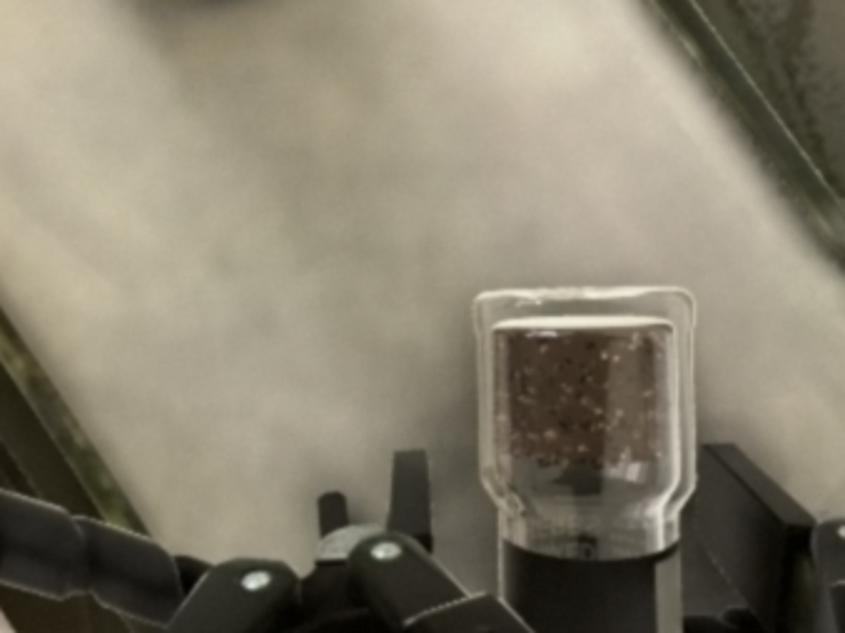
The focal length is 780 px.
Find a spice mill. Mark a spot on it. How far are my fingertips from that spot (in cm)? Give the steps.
Where the fingertips would meet: at (555, 479), depth ≈ 16.8 cm
Spice mill: at (606, 397), depth ≈ 13.3 cm
Forward = object depth - fingertip depth = 13.3 - 16.8 = -3.5 cm
Right of the fingertips ≈ 0.4 cm
Down from the fingertips ≈ -2.3 cm
Distance = √(forward² + right² + down²) = √((-3.5)² + 0.4² + (-2.3)²) = 4.2 cm
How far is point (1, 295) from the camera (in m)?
0.188
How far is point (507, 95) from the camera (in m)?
0.177
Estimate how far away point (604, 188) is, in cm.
17.5
